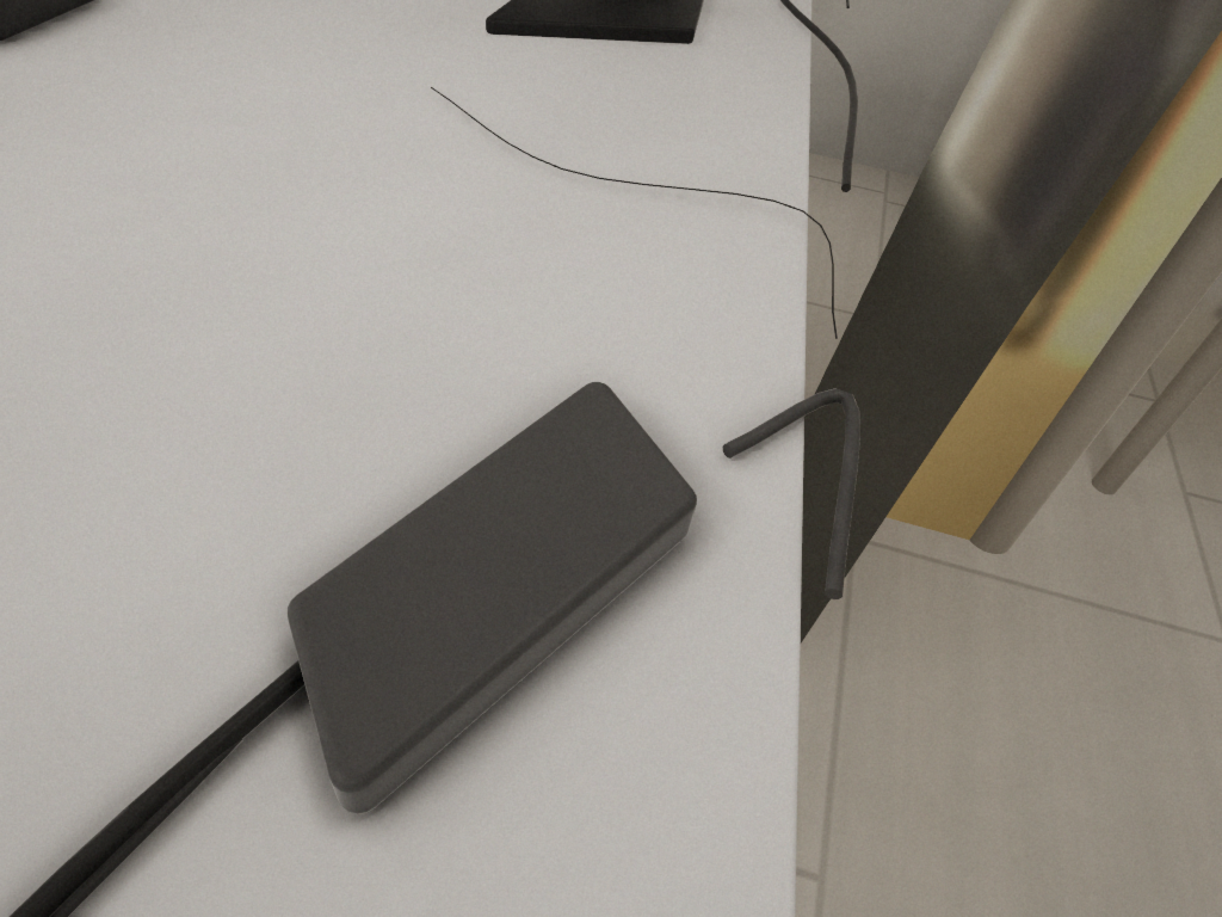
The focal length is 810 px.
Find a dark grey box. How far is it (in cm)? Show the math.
Location: (587, 478)
Endpoints: (314, 720), (645, 432)
Size in the image = sqrt((645 - 314)**2 + (720 - 432)**2) = 439 px
Real size ~ 9.2 cm
Distance from the camera = focal length * real size / size in the image = 810 * 9.2 / 439 = 17.0 cm
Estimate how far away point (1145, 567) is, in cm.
114.7
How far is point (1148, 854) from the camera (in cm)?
87.1
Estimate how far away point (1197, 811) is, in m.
0.909
